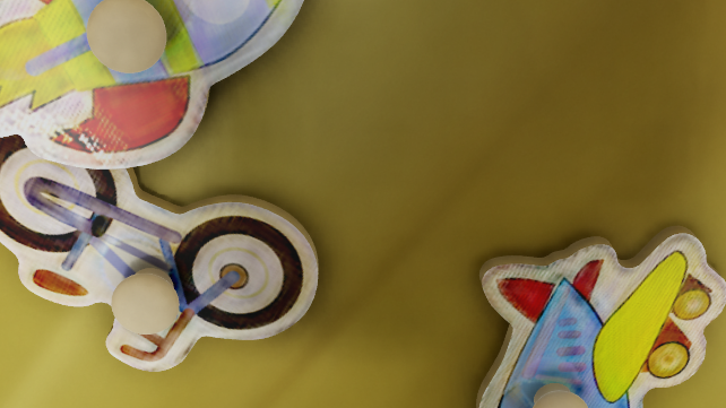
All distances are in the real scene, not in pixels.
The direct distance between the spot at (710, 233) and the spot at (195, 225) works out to 9.9 cm.
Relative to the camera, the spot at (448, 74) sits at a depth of 15.2 cm.
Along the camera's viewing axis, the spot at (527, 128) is 15.6 cm out.
